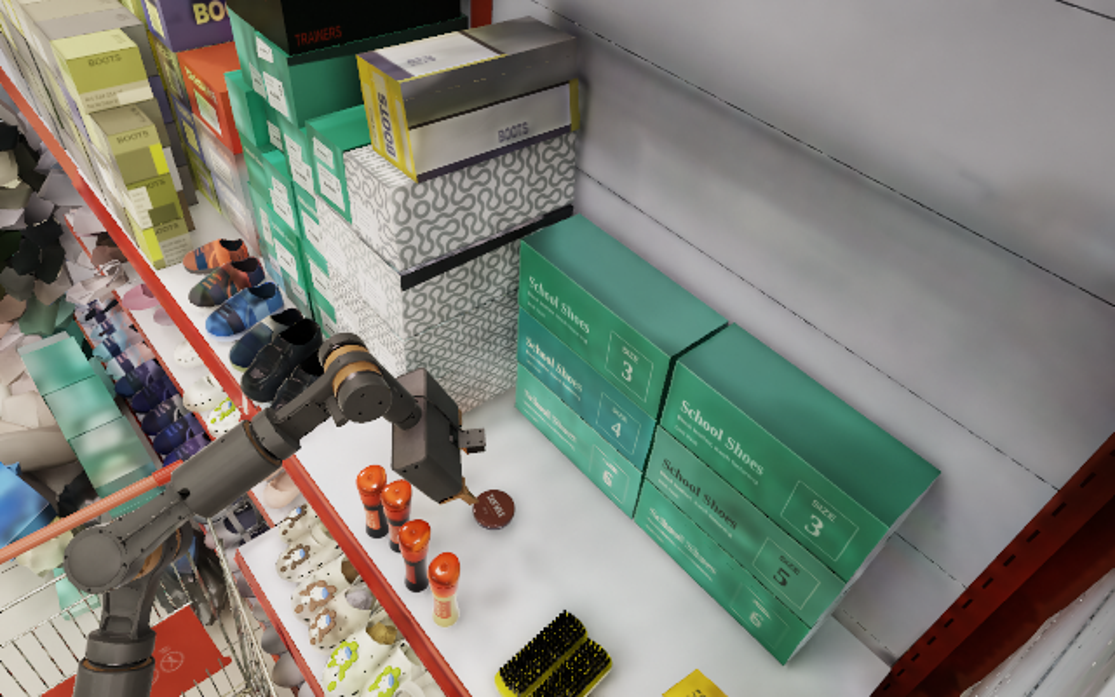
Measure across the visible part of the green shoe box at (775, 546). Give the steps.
Actual size ≈ 31.1 cm
Opposite edges: (649, 482), (851, 585)
Size in pixels = √((851 − 649)² + (585 − 482)²) = 227 px
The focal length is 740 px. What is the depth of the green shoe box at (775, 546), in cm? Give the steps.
Distance = focal length × actual size ÷ size in pixels = 740 × 31.1 ÷ 227 = 101.4 cm
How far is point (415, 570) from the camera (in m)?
1.012
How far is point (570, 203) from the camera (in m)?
1.125
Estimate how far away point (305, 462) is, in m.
1.194
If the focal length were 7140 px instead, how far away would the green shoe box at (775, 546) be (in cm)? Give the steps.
Distance = focal length × actual size ÷ size in pixels = 7140 × 31.1 ÷ 227 = 978.2 cm
